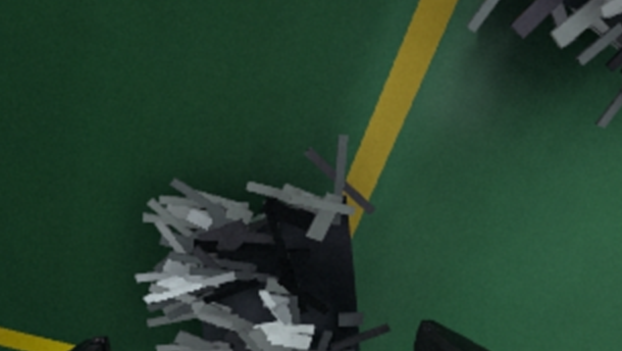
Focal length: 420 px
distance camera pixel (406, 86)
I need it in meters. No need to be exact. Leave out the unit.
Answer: 0.12
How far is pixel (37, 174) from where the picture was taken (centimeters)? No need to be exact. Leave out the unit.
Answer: 11
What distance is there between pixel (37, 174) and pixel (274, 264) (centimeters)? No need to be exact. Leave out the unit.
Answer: 8
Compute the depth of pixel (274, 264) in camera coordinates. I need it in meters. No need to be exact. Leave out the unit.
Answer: 0.10
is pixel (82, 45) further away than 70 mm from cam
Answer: Yes.
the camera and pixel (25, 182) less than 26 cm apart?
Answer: Yes.
